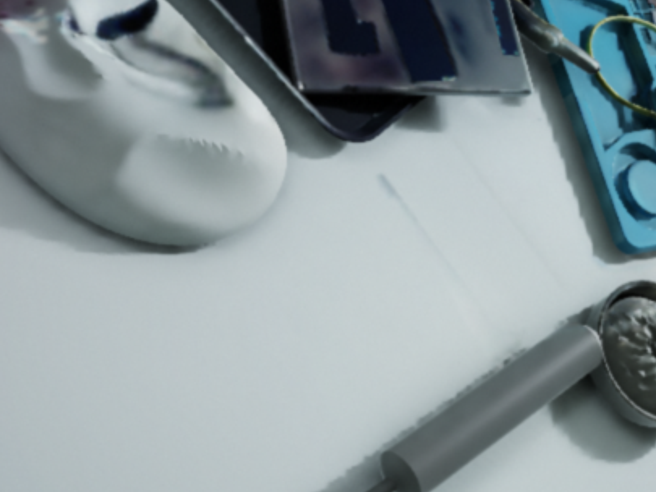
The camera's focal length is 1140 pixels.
Could you check which is nearer to the camera, pixel (412, 170) or the grey desoldering pump at (410, 457)? The grey desoldering pump at (410, 457) sits closer.
Quick one: depth of pixel (462, 371)? Roughly is fine. The depth is 16 inches.
How far away does pixel (446, 395) sit from the point where this was shot? Roughly is fine. 16 inches, roughly.
From where this photo was taken, how far away is pixel (475, 371)? Roughly is fine. That's 16 inches.
Estimate the distance from the camera to pixel (268, 157). Roughly is fine. It's 15 inches away.
